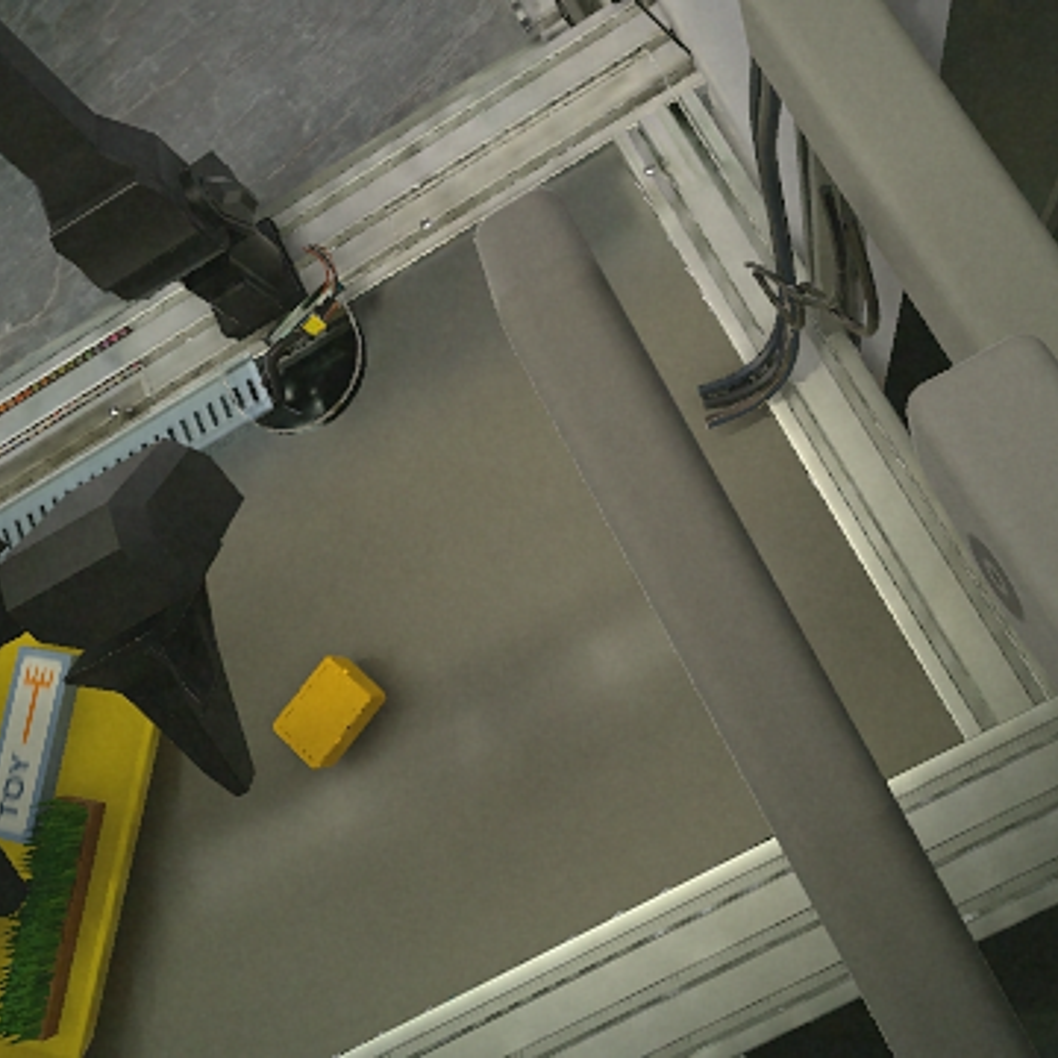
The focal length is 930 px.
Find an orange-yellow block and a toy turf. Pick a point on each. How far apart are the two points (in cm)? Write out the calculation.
Orange-yellow block: pixel (301, 724), depth ≈ 55.2 cm
Toy turf: pixel (30, 965), depth ≈ 55.8 cm
Difference across the image ≈ 21.9 cm
Depth difference = 55.8 - 55.2 = 0.6 cm
Straight-line distance = √(difference across the image² + depth difference²) = √(21.9² + 0.6²) = 21.9 cm
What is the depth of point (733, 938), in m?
0.503
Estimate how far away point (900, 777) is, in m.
0.498
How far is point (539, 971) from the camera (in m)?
0.522
